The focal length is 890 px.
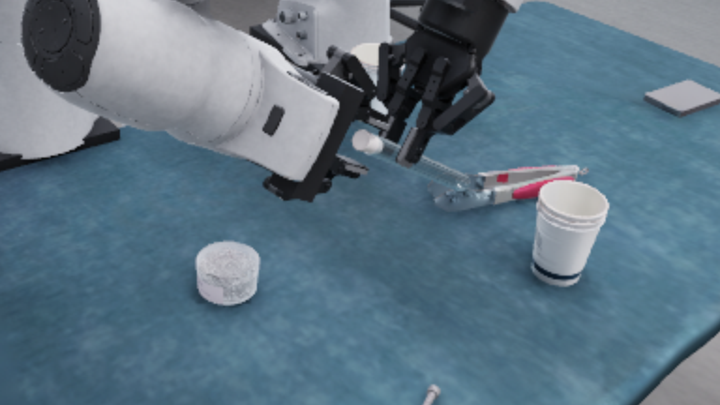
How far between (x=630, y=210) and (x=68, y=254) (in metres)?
0.663

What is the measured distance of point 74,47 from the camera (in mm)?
520

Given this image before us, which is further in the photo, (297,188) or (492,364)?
(492,364)

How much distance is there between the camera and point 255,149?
62.0 centimetres

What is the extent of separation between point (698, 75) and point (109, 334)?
1082 mm

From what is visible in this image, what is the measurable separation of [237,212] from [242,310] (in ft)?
0.562

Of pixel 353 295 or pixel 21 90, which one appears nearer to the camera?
pixel 353 295

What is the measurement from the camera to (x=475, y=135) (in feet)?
4.044

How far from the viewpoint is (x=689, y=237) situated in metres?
1.065

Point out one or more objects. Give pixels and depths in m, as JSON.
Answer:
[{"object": "clear jar", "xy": [220, 291], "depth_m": 0.876}, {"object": "flat box", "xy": [696, 94], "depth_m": 1.390}, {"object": "clear test tube", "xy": [445, 173], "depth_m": 0.921}]

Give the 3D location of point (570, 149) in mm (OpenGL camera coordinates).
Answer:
(292, 74, -1226)

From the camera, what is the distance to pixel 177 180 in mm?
1070

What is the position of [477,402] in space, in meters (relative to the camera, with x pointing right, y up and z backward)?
(0.106, -0.180, -0.806)

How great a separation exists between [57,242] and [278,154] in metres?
0.432

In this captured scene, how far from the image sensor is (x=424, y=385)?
2.686 feet

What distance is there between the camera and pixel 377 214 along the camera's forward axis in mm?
1047

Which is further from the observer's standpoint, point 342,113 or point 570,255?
point 570,255

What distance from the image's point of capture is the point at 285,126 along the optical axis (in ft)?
2.010
